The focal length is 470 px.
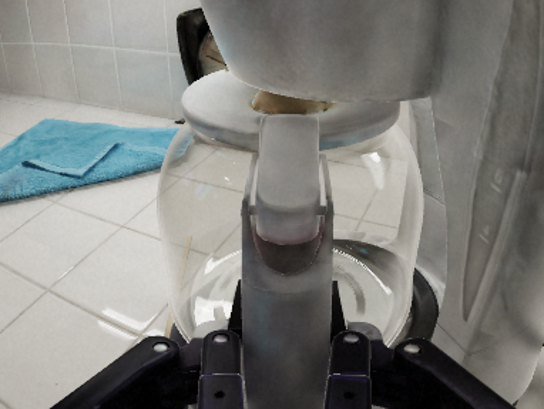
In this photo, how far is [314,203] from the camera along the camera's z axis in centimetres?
14.3

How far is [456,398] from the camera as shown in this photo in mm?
113

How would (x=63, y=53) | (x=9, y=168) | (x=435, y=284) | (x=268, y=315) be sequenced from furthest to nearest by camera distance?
1. (x=63, y=53)
2. (x=9, y=168)
3. (x=435, y=284)
4. (x=268, y=315)

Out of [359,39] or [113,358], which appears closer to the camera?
[359,39]

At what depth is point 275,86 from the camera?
7.04 inches

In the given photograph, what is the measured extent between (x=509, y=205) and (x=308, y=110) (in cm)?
9.9

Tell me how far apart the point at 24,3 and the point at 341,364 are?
876mm

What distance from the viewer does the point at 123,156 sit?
584mm

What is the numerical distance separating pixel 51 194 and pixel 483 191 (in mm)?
510

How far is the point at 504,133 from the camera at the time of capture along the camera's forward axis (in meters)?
0.141

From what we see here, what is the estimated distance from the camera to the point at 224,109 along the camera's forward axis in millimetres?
202

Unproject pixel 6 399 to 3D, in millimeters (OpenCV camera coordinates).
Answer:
(-197, 147, 294)

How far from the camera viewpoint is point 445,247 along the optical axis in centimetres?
31.2

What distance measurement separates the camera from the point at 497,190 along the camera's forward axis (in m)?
0.153

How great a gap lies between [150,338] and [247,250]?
42 mm

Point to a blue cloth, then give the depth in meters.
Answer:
(14, 170), 0.557 meters

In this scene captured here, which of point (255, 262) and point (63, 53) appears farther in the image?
point (63, 53)

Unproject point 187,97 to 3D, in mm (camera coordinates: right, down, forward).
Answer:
(-40, -49, 213)
